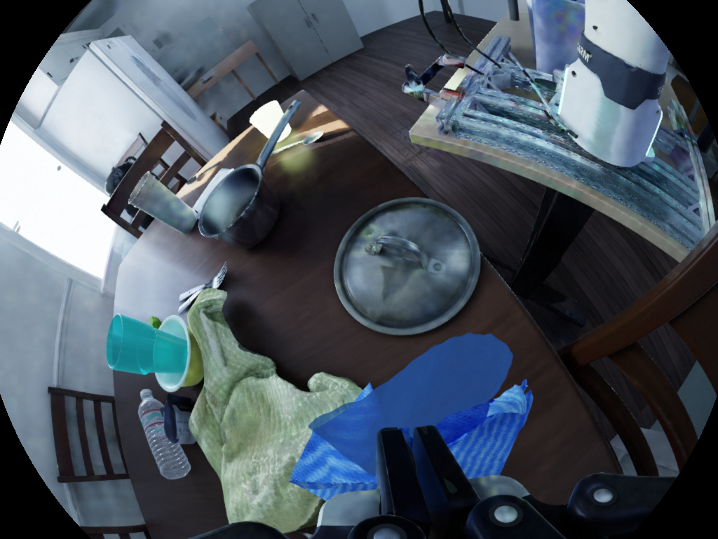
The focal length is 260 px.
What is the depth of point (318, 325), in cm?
33.9
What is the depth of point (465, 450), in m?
0.129
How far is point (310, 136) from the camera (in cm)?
51.8
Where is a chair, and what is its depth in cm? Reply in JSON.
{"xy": [646, 309], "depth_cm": 11.2}
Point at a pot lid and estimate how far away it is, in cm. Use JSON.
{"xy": [396, 241], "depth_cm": 28.6}
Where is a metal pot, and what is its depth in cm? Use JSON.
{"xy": [247, 219], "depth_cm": 38.5}
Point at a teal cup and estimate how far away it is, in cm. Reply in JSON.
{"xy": [160, 347], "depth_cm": 31.1}
